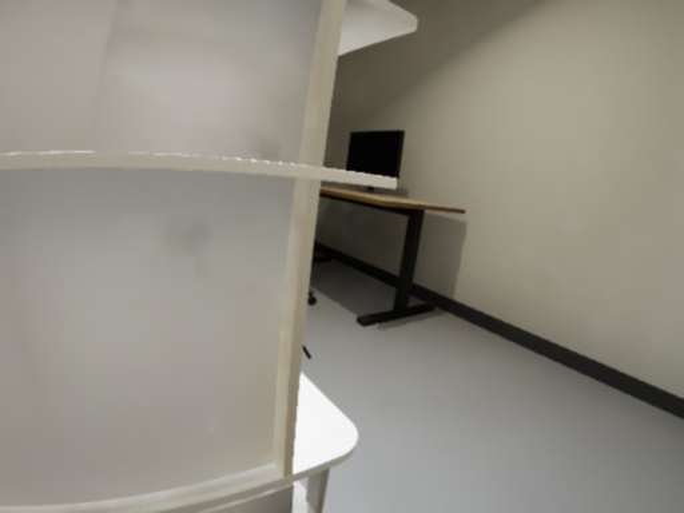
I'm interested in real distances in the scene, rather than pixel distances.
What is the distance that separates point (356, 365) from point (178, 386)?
1373 mm

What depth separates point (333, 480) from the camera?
833mm

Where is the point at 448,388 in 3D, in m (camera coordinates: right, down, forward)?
(0.468, 0.580, 1.374)

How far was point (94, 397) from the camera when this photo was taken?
0.551 feet

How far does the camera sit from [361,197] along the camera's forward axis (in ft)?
5.99

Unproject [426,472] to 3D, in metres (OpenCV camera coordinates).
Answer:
(0.263, 0.668, 0.885)

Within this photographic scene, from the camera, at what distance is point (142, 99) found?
0.480ft

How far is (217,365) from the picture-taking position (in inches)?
8.59

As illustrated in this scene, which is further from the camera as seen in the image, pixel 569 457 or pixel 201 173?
pixel 569 457

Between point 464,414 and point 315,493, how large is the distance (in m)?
1.00

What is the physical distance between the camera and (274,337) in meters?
0.24

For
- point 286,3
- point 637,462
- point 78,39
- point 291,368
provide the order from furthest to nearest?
point 637,462
point 291,368
point 286,3
point 78,39

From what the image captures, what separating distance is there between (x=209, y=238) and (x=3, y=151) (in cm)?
13.5

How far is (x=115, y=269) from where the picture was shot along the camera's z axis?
0.16m

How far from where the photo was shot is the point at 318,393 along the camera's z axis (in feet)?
1.32

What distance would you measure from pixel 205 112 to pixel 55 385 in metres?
0.19

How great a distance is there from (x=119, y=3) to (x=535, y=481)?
4.393ft

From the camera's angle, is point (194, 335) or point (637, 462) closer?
point (194, 335)

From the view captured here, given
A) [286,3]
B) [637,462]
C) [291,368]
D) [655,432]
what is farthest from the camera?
[655,432]

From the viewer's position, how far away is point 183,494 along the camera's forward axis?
216 millimetres

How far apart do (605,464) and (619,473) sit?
72 millimetres

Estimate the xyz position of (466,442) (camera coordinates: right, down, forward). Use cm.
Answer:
(44.2, 65.9, 102.3)

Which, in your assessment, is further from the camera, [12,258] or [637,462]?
[637,462]
